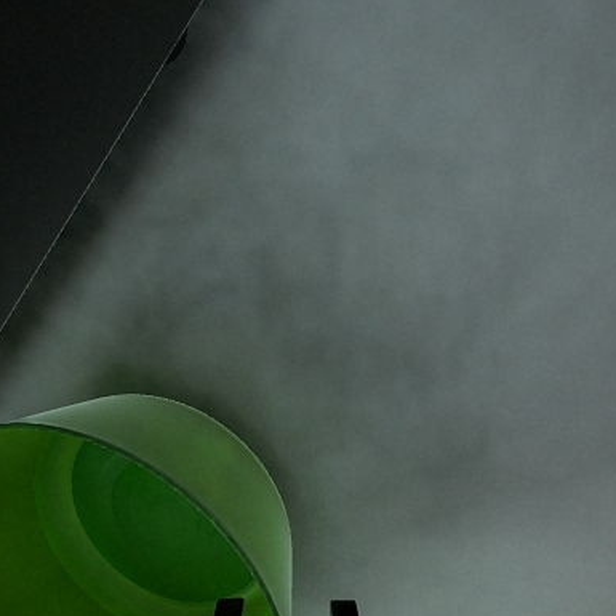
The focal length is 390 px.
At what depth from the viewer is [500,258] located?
106 millimetres

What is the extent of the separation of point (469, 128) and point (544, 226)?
3.1 centimetres

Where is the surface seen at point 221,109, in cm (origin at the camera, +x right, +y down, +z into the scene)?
(-2.4, -5.5, 11.2)

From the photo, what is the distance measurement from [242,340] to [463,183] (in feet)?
0.25

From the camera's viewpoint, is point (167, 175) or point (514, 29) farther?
point (167, 175)

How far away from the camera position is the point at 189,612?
0.15 metres

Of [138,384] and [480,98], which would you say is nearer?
[480,98]

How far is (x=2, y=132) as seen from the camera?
2.67 inches

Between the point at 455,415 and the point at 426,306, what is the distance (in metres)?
0.03

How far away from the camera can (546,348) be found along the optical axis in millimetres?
108

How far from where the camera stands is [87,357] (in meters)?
0.14

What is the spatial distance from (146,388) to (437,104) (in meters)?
0.12

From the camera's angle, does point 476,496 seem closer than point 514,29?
No

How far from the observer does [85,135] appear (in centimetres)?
8.4

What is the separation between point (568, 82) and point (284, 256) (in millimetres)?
79

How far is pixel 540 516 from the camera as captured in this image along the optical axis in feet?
0.38

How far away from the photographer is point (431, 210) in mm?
107

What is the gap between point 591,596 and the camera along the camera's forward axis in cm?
11.9

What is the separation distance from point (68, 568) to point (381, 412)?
142 mm

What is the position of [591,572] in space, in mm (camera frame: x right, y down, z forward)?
(84, 79, 117)

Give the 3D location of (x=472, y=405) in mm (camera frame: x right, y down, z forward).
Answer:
(47, 29, 115)
